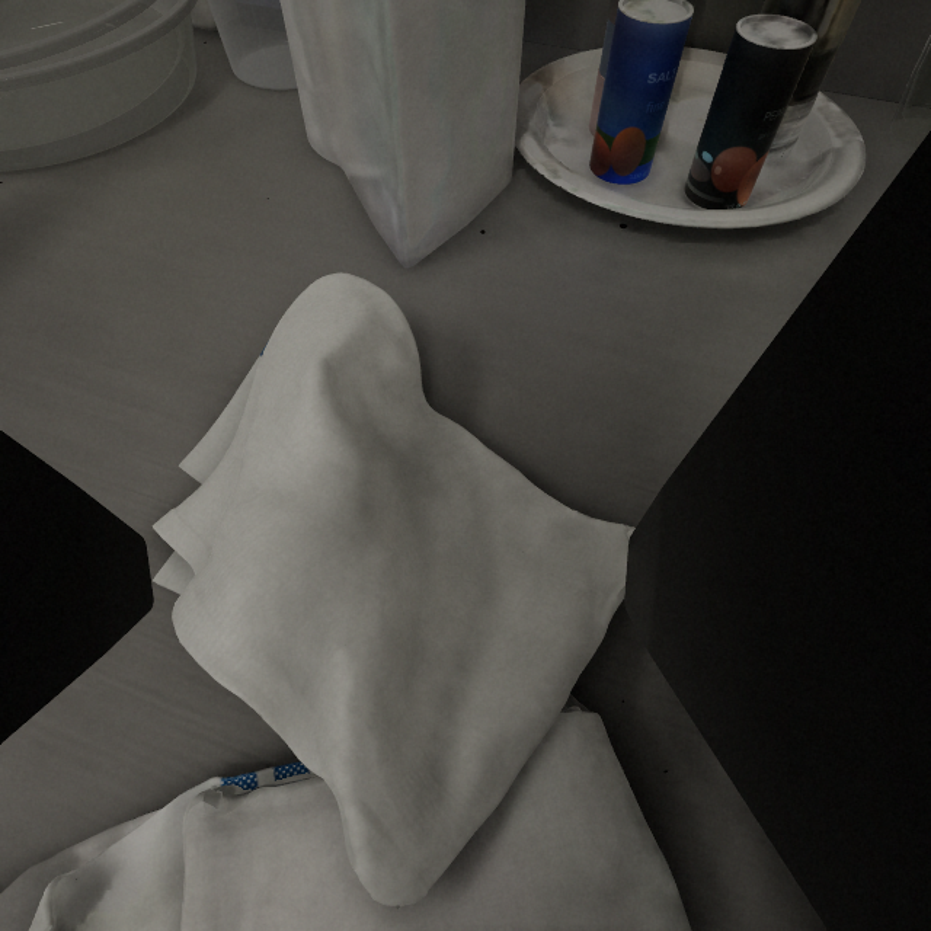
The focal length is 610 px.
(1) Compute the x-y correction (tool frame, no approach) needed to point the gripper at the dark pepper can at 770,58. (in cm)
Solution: For a straight-on approach to the dark pepper can at 770,58, shift the end effector 16.3 cm to the right and 16.0 cm up.
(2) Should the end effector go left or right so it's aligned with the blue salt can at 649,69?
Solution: Compared with the jaws, the blue salt can at 649,69 is off to the right.
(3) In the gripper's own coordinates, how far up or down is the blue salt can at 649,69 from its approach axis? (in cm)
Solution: The up/down offset of the blue salt can at 649,69 from the tool axis, in gripper coordinates, is 16.6 cm up.
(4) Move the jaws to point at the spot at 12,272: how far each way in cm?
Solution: Lining the jaws up with the spot at 12,272 requires a translation of 23.8 cm to the left and 5.9 cm up.
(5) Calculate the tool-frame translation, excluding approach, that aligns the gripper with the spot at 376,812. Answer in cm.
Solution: To center the spot at 376,812 on the tool axis, the gripper moves 1.0 cm to the left and 7.9 cm down.
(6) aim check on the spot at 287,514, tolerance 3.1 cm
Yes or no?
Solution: no
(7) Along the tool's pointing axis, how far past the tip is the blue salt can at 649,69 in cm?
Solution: Ignoring sideways offset, the blue salt can at 649,69 is ahead of the fingertips along the gripper's pointing direction by 28.9 cm.
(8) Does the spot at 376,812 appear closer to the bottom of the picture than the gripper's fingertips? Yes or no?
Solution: Yes.
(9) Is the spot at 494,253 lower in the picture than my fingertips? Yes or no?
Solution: No.
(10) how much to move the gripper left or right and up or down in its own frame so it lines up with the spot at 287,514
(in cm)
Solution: In the gripper's own frame, pointing the fingers straight at the spot at 287,514 calls for a shift of 4.3 cm to the left and 2.3 cm down.
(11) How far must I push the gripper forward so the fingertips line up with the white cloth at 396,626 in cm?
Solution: To be level with the white cloth at 396,626, the gripper must still advance 7.2 cm.
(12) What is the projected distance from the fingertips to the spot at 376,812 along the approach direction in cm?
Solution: Counting only the direction the gripper points, the spot at 376,812 is ahead of the jaw tips by 3.6 cm.
